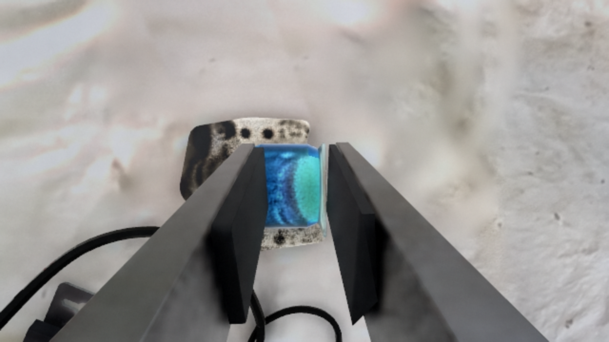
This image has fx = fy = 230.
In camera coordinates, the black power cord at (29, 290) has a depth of 9 centimetres.
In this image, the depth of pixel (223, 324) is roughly 4 centimetres.
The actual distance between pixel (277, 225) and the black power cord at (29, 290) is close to 11 centimetres.
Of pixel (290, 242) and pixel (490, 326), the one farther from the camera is pixel (290, 242).
